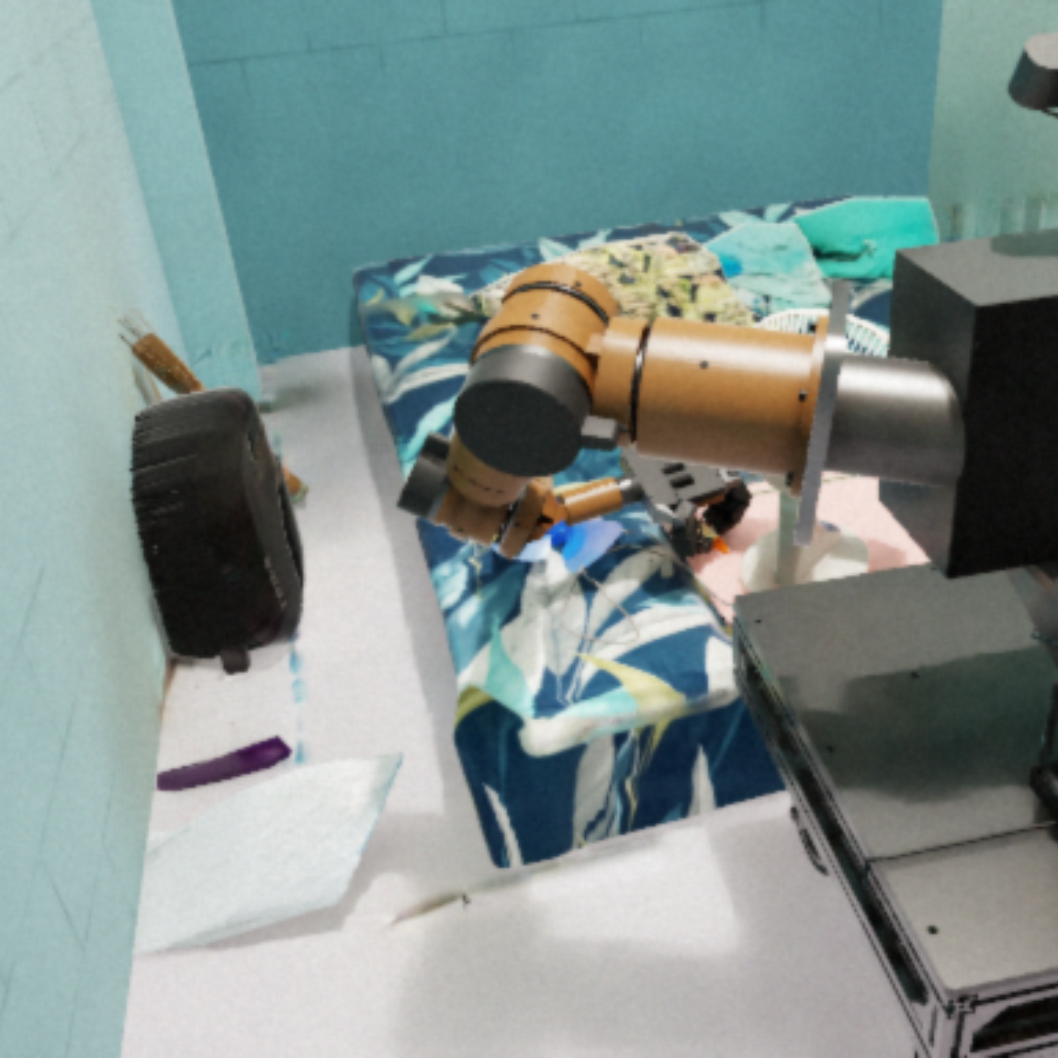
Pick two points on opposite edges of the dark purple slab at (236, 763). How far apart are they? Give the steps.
Real size: about 22.1 cm
Edges: (154, 789), (288, 747)
Size in the image = sqrt((288 - 154)^2 + (789 - 747)^2) = 140 px
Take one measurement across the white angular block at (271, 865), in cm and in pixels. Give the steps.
Real size: about 18.1 cm
Edges: (248, 788), (287, 917)
Size in the image = sqrt((287 - 248)^2 + (917 - 788)^2) = 135 px
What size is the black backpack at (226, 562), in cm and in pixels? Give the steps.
Real size: about 51.0 cm
Edges: (190, 394), (249, 668)
Size in the image = sqrt((249 - 190)^2 + (668 - 394)^2) = 280 px
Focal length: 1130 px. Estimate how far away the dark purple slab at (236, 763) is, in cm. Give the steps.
Distance from the camera = focal length * real size / size in the image = 1130 * 22.1 / 140 = 178.4 cm
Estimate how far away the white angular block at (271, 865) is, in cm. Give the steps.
Distance from the camera = focal length * real size / size in the image = 1130 * 18.1 / 135 = 151.5 cm
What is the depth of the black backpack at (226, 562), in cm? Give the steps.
Distance from the camera = focal length * real size / size in the image = 1130 * 51.0 / 280 = 205.8 cm
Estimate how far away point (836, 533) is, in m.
1.693
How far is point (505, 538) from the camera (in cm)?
133.0
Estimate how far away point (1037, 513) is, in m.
1.027
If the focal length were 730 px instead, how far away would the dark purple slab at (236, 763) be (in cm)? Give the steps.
Distance from the camera = focal length * real size / size in the image = 730 * 22.1 / 140 = 115.2 cm
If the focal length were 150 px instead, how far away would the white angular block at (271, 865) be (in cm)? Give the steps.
Distance from the camera = focal length * real size / size in the image = 150 * 18.1 / 135 = 20.1 cm
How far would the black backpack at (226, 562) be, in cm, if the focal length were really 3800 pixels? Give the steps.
Distance from the camera = focal length * real size / size in the image = 3800 * 51.0 / 280 = 692.1 cm
